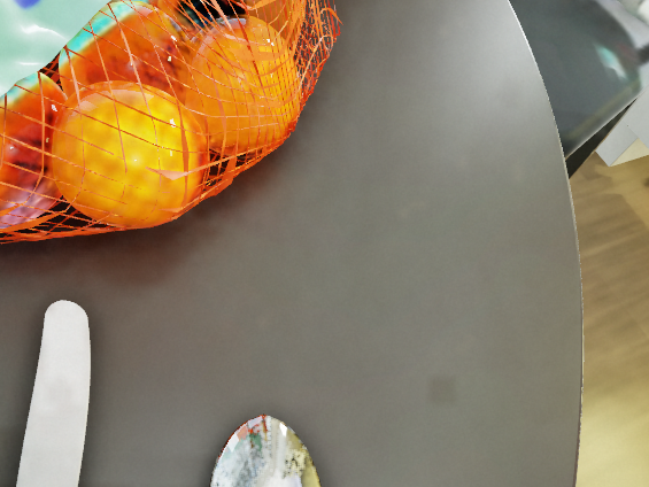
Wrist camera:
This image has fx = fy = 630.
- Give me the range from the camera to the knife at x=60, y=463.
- 7.0 inches.
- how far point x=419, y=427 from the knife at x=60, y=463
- 4.5 inches.
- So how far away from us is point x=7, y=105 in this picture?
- 7.4 inches.
